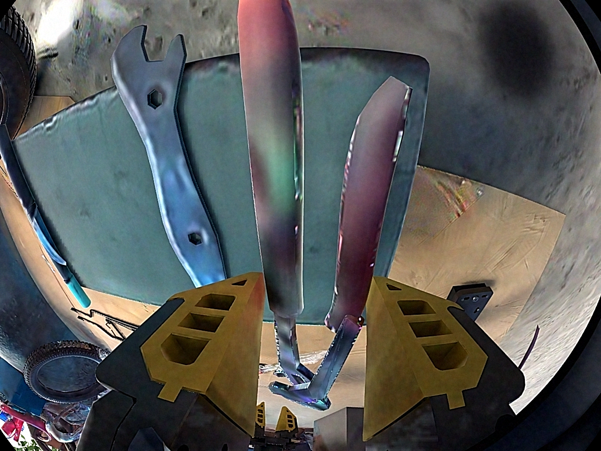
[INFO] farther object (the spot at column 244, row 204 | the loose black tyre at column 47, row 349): loose black tyre at column 47, row 349
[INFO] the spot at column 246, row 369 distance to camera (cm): 6.6
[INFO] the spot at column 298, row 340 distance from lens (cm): 42.0
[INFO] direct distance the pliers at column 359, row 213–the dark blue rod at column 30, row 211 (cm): 29.1
